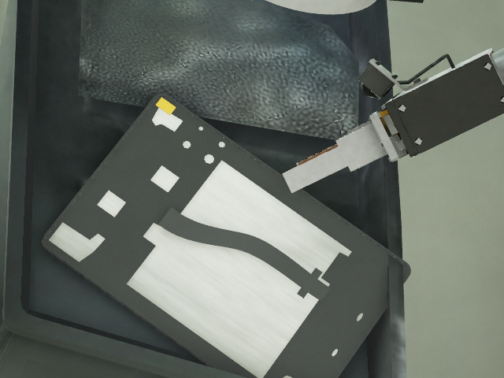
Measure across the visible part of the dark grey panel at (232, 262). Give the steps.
True span: about 24.6 cm
Opposite edges: (97, 167), (357, 349)
Span in pixels = sqrt((357 - 97)^2 + (349 - 167)^2) = 317 px
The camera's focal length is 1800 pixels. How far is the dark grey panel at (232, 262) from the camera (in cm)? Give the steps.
Depth = focal length * true span / span in pixels = 1800 * 24.6 / 317 = 139.7 cm
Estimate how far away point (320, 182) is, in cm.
147.1
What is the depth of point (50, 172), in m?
1.415
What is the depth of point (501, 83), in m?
1.286
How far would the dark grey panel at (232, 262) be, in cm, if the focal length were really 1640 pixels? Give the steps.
Depth = focal length * true span / span in pixels = 1640 * 24.6 / 317 = 127.3 cm
